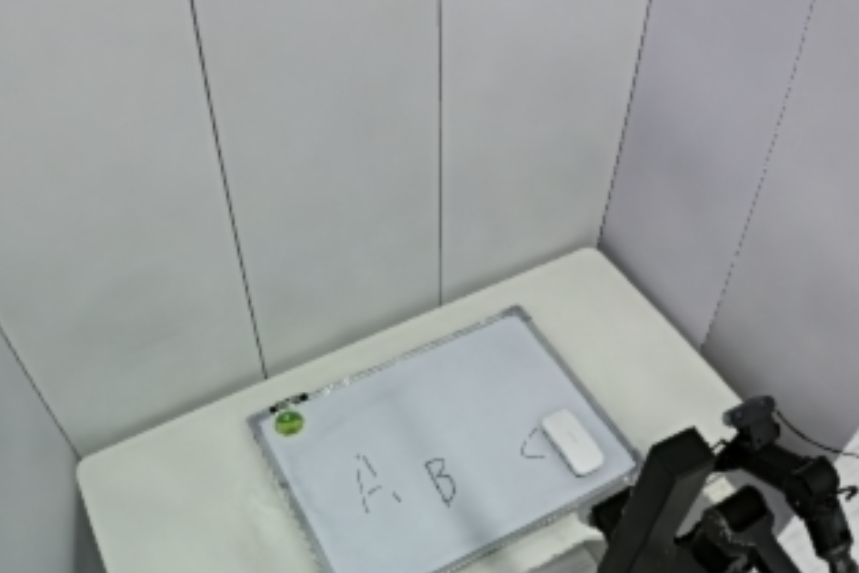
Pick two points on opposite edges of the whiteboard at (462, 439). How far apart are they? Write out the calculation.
Actual size ≈ 58.5 cm
Endpoints: (297, 521), (580, 381)
Apparent size = √((580 − 297)² + (521 − 381)²) = 316 px
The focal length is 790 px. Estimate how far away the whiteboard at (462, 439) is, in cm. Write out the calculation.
Depth = focal length × actual size ÷ apparent size = 790 × 58.5 ÷ 316 = 146.2 cm
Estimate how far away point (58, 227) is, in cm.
105.4
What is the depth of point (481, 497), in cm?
131.5
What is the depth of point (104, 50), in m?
0.90
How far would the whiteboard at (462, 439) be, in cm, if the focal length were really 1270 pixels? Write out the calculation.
Depth = focal length × actual size ÷ apparent size = 1270 × 58.5 ÷ 316 = 235.1 cm
